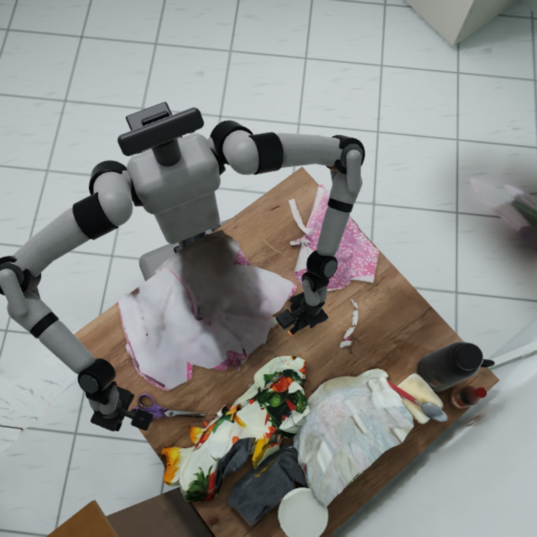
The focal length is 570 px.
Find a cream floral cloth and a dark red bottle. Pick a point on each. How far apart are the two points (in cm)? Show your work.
Cream floral cloth: pixel (284, 392), depth ≈ 158.9 cm
Dark red bottle: pixel (460, 396), depth ≈ 154.6 cm
Difference in the image plane ≈ 47.9 cm
Depth difference = 158.9 − 154.6 = 4.3 cm
Distance = √(difference in the image plane² + depth difference²) = √(47.9² + 4.3²) = 48.1 cm
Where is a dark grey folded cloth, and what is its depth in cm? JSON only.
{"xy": [268, 482], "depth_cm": 152.3}
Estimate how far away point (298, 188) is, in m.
1.842
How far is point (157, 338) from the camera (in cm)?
168.0
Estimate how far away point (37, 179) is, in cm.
271.2
